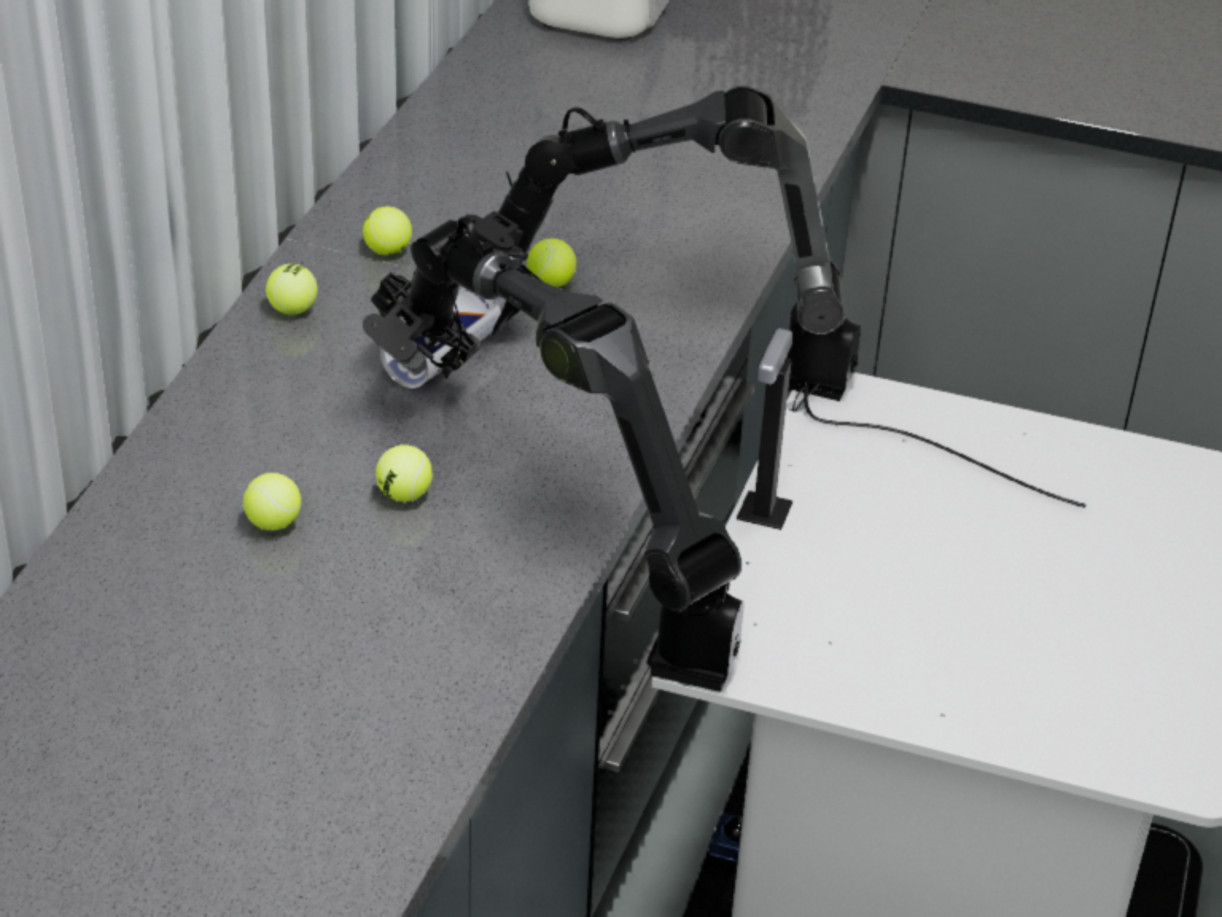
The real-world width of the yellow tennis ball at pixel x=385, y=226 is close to 0.07m.
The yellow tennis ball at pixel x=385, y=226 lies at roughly 3.04m from the camera.
